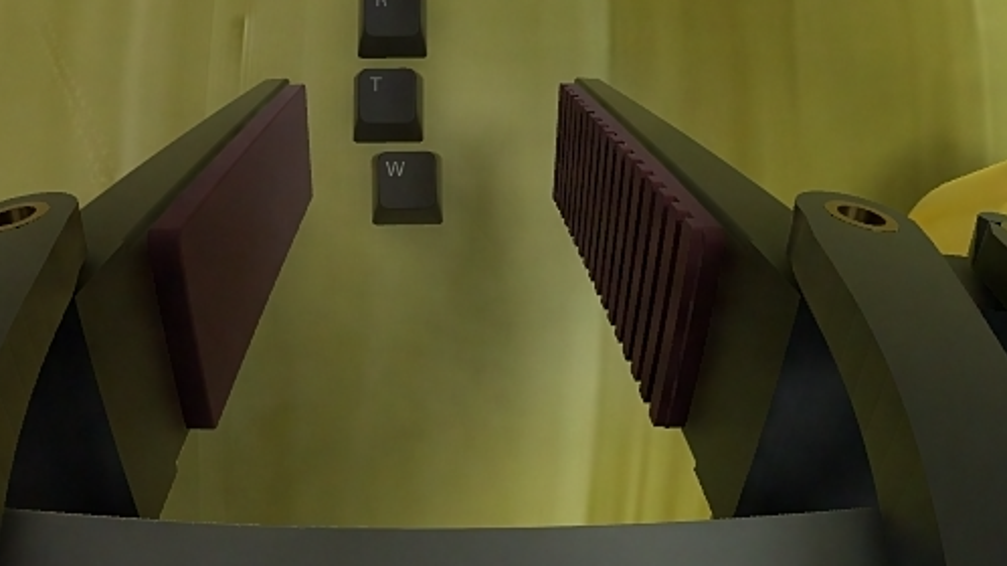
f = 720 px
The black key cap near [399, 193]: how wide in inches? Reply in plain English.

0.7 inches

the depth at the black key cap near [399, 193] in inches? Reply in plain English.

Approximately 6.7 inches.

